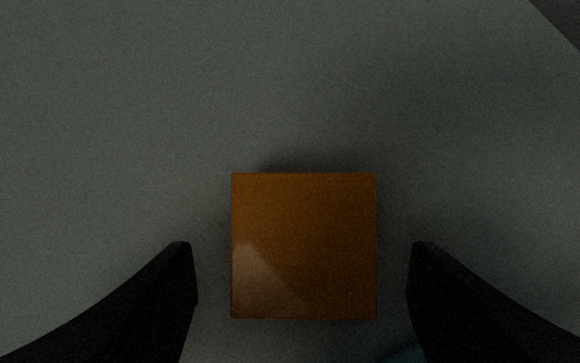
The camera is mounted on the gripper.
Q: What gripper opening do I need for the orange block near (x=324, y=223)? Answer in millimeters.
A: Just about 39 mm.
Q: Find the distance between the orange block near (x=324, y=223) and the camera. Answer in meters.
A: About 0.112 m from the camera.
